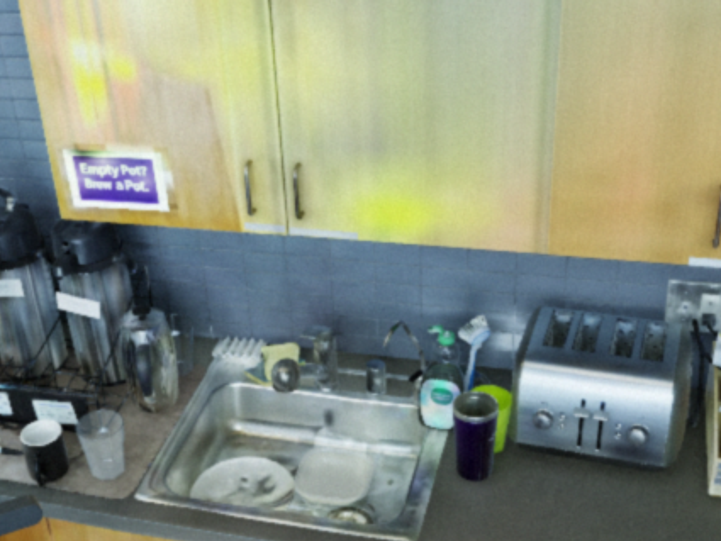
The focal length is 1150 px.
Prompt: Please work out how wide the silver toaster at x=621, y=392 is. Measure in meters. Tell me briefly.
Response: For the silver toaster at x=621, y=392, the width is 0.31 m.

